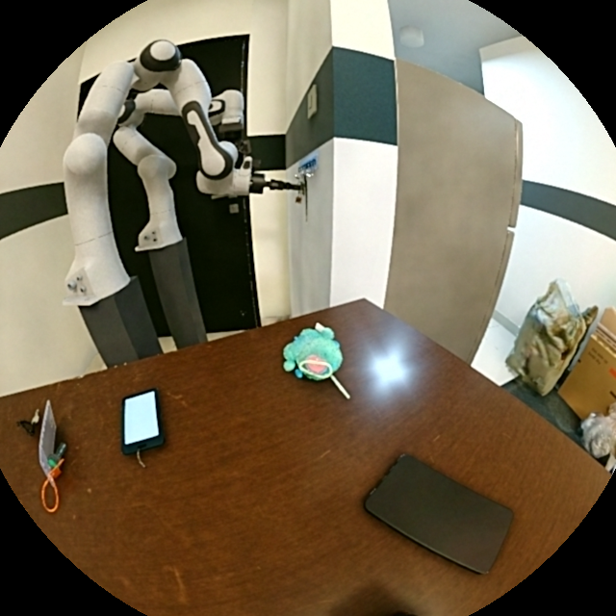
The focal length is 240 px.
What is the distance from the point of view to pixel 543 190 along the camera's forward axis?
1.048 metres

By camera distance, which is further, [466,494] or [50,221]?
[50,221]

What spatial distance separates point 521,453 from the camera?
0.604 ft

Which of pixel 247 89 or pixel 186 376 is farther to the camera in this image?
pixel 247 89

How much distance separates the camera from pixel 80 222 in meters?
0.340

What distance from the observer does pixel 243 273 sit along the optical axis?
5.061 ft

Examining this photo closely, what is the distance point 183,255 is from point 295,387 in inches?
34.89

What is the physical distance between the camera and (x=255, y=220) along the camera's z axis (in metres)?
1.390

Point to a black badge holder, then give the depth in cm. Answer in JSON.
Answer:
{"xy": [141, 415], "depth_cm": 25.6}

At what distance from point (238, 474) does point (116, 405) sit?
0.755 ft

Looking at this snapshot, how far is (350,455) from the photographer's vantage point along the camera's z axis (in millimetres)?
234

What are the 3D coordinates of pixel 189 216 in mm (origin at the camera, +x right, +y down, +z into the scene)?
(-738, -571, 1286)

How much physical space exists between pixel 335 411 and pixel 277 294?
140.7 cm

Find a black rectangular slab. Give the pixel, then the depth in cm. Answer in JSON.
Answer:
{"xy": [424, 505], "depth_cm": 16.0}

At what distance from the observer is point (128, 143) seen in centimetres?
61.0

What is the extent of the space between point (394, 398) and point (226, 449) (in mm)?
231

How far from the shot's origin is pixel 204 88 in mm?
423

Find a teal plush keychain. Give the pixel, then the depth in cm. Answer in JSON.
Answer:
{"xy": [320, 361], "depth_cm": 31.7}

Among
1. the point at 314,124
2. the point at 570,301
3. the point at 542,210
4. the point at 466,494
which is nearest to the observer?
the point at 466,494

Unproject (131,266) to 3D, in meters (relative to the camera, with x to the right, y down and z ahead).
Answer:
(-1.232, -0.292, 1.337)
